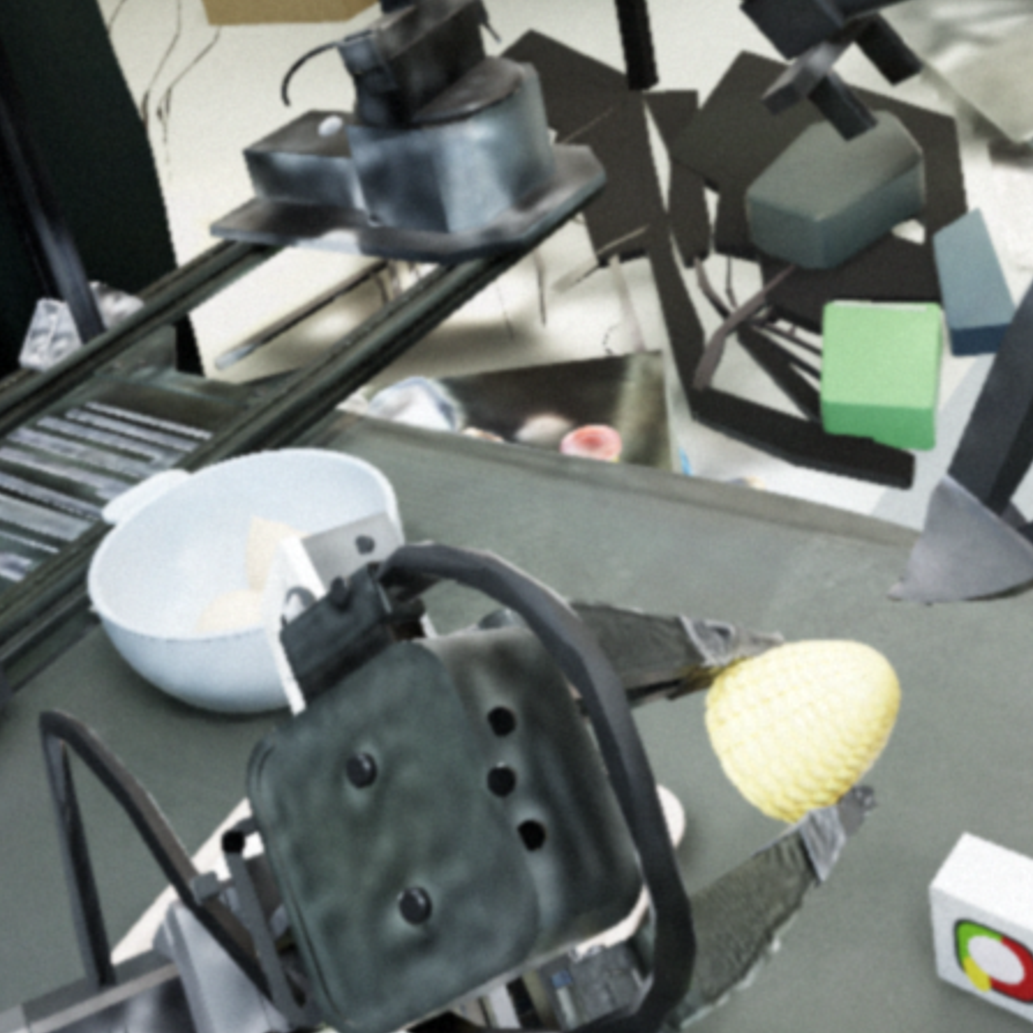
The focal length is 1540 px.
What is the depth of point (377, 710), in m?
0.225
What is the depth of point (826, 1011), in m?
0.429
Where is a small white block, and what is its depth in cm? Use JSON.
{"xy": [1013, 957], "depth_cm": 40.7}
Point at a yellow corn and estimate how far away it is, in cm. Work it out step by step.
Position in the image: (830, 689)
Opposite edges: (723, 765), (896, 679)
Apparent size = sqrt((896 - 723)**2 + (765 - 679)**2) = 193 px
Actual size ~ 4.3 cm
Depth = focal length * actual size / apparent size = 1540 * 4.3 / 193 = 34.3 cm
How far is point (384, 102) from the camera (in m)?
0.854
